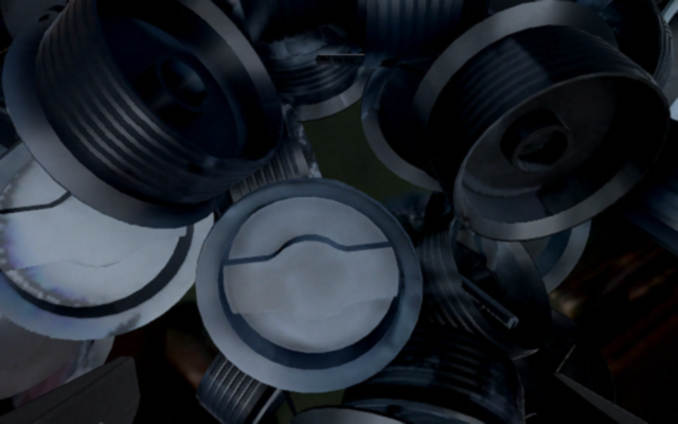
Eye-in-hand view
pointing at the round cap seen at (x=175, y=88): required horizontal and vertical move
Measure in inches. Use a full sentence.
To point right at the round cap seen at (x=175, y=88), I need to shift 2.1 in to the left and 2.5 in up.
Tell me the gap between the fingertips and pixel (x=657, y=343). Measure in inches. Use a full sentence.
From the fingertips, the distance to pixel (x=657, y=343) comes to 8.6 in.
Along the gripper's pointing direction, how far is the fingertip plane from the round cap seen at (x=175, y=88) (inches)? Use a full sentence.
For the fingertips to be even with the round cap seen at (x=175, y=88), the arm must advance 2.5 in.
Tell me whether pixel (x=370, y=301) sits left of the fingers.
Nope
Which way must you shift to be aligned with pixel (x=40, y=348): left or right? Use a full sentence.
To grasp pixel (x=40, y=348), the jaws have to slide left.
